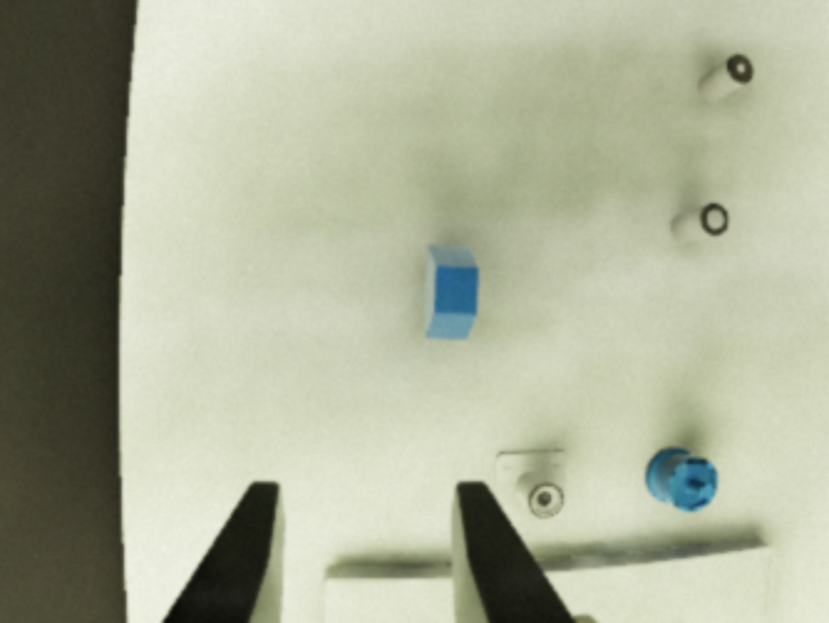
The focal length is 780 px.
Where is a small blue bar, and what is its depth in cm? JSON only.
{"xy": [457, 313], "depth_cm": 16.0}
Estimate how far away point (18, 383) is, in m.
0.187
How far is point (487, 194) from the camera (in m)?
0.189
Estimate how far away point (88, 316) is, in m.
0.189
